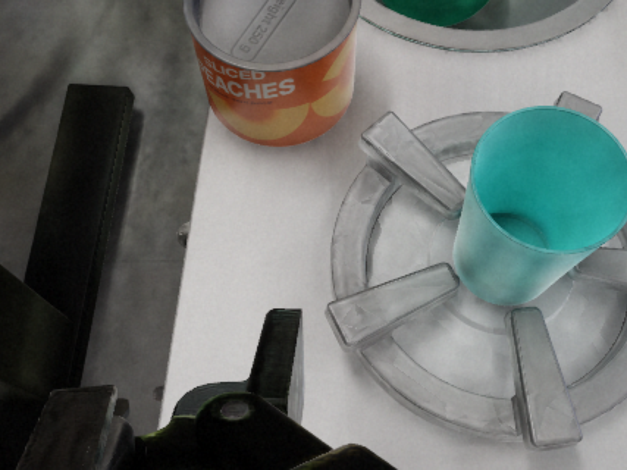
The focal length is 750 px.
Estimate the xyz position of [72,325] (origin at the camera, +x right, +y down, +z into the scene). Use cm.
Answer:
(-22.8, 8.5, 71.0)

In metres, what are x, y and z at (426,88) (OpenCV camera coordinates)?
(0.049, -0.064, 0.327)

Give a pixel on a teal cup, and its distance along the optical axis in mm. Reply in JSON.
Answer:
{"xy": [541, 160], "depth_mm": 254}

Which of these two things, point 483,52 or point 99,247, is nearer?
point 483,52

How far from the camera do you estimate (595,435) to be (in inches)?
10.61

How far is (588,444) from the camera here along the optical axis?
268mm

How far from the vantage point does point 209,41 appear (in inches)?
10.55

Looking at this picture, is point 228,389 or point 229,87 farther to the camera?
point 229,87

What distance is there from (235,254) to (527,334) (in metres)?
0.116

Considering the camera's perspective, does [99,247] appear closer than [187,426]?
No

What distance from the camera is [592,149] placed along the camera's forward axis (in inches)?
9.25

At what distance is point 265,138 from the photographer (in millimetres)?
310

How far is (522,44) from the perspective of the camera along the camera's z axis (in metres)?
0.331

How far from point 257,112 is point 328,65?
0.115ft

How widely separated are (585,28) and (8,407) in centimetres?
59.0

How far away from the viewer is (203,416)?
0.365 ft

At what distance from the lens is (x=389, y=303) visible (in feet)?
0.864

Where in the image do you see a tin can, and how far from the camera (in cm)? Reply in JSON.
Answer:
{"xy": [285, 105], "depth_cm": 28.5}

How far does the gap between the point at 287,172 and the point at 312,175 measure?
11mm
